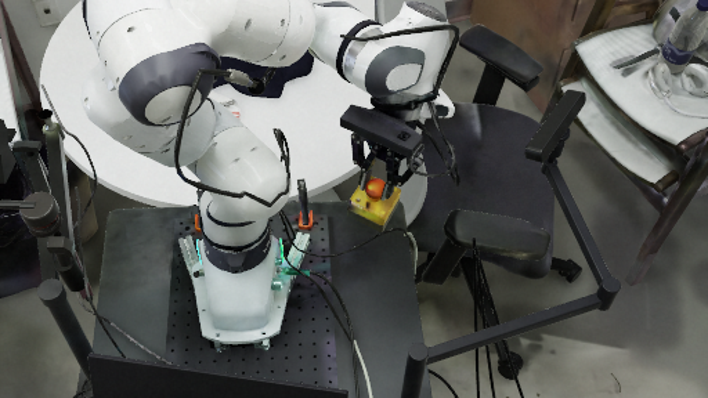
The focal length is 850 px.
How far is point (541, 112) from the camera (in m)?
2.997
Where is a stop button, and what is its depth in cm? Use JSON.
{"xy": [375, 213], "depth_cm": 150.2}
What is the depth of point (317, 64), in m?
2.068
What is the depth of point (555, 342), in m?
2.455
